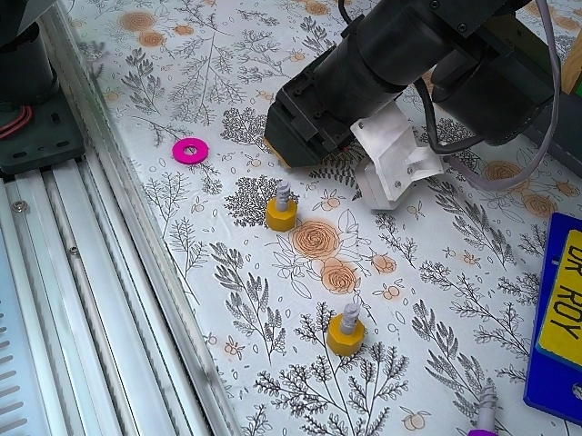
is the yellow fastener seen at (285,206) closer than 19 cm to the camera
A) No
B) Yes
A) No
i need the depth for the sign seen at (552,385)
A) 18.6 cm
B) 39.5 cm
B) 39.5 cm
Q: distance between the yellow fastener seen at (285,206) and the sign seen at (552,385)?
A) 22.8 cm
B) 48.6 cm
A) 22.8 cm
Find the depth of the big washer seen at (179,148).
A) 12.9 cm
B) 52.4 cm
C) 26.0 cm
B) 52.4 cm
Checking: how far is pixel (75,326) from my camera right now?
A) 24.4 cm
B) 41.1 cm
B) 41.1 cm
